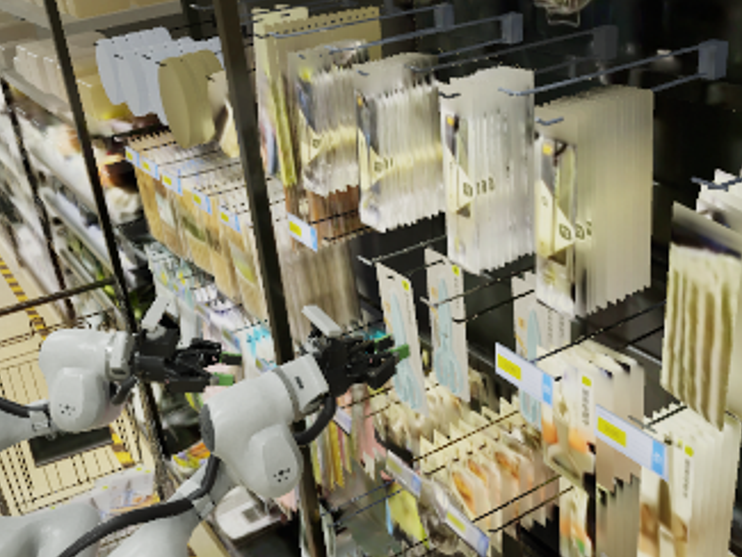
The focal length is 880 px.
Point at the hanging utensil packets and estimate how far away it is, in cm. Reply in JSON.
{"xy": [599, 208], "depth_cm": 105.5}
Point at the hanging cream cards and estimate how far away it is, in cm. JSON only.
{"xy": [715, 350], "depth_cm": 81.1}
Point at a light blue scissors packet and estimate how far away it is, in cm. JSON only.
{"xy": [405, 389], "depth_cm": 149.6}
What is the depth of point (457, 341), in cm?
148.1
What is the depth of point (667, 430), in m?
0.985
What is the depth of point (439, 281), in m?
1.471
